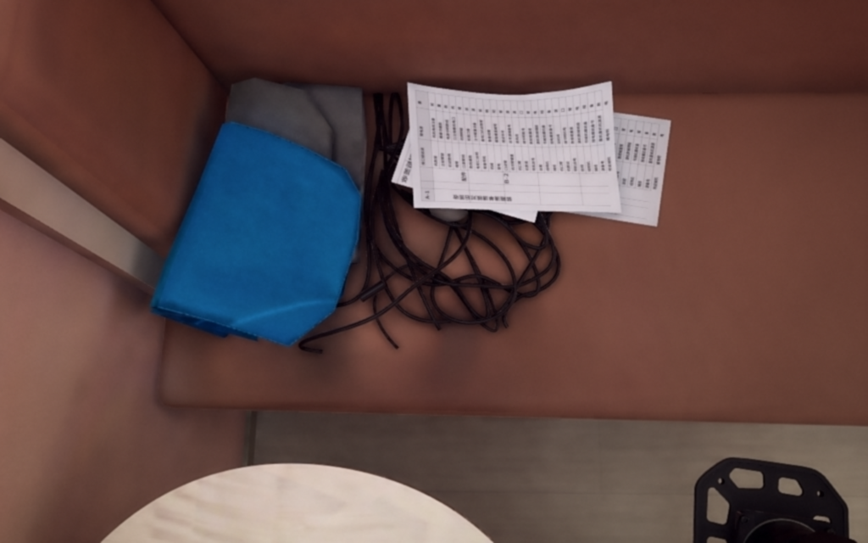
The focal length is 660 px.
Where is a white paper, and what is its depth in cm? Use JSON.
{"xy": [404, 172], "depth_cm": 97.2}
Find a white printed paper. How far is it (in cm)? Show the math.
Pixel: (480, 140)
Edge pixels: (411, 148), (614, 147)
Apparent span = √((614 - 411)² + (148 - 147)²) = 203 px
Physical span ≈ 30.6 cm
Depth = focal length · physical span / apparent span = 660 · 30.6 / 203 = 99.5 cm
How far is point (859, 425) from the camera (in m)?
0.939
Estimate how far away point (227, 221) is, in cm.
91.5
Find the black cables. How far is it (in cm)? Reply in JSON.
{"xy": [397, 237], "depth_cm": 97.7}
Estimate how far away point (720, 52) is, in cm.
91.2
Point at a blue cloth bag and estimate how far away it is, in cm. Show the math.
Pixel: (276, 266)
Edge pixels: (233, 334), (301, 146)
Apparent span = √((301 - 233)² + (334 - 146)²) = 200 px
Physical span ≈ 29.6 cm
Depth = focal length · physical span / apparent span = 660 · 29.6 / 200 = 97.7 cm
